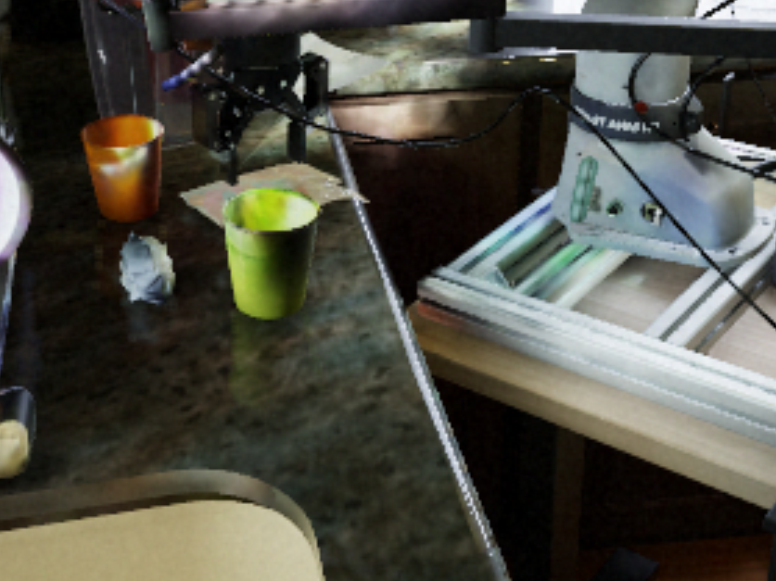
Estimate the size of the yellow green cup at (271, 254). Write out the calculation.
Real span ≈ 11.0 cm
Edges: (271, 189), (271, 318)
Apparent span = 318 - 189 = 129 px
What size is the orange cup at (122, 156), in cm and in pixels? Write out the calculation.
Real span ≈ 10.9 cm
Edges: (122, 113), (122, 222)
Apparent span = 222 - 113 = 109 px
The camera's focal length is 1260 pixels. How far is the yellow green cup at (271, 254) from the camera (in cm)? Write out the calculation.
Distance from the camera = focal length · real span / apparent span = 1260 · 11.0 / 129 = 107.4 cm
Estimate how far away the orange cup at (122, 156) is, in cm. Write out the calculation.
Distance from the camera = focal length · real span / apparent span = 1260 · 10.9 / 109 = 126.0 cm
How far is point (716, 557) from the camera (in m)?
2.053
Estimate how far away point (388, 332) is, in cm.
101.0
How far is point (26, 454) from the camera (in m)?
0.852
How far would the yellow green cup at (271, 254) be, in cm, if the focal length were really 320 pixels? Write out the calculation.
Distance from the camera = focal length · real span / apparent span = 320 · 11.0 / 129 = 27.3 cm
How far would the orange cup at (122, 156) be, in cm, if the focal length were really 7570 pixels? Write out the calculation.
Distance from the camera = focal length · real span / apparent span = 7570 · 10.9 / 109 = 757.0 cm
